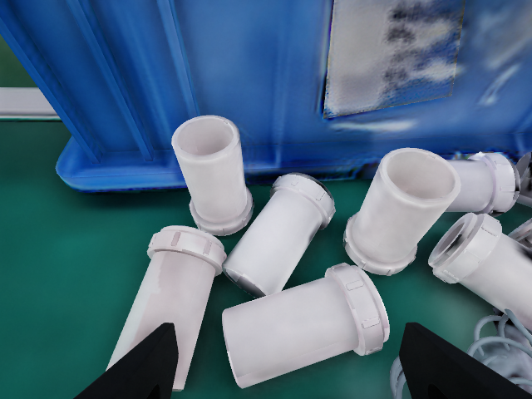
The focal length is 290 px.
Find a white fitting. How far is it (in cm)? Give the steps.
Pixel: (272, 322)
Edge pixels: (225, 343), (382, 301)
Size in pixels = √((382 − 225)² + (343 − 301)²) = 163 px
True size ≈ 5.0 cm
Depth = focal length × true size ÷ size in pixels = 290 × 5.0 ÷ 163 = 8.9 cm
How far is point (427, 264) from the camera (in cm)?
12.6
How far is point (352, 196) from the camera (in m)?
0.150
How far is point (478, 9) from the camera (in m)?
0.102
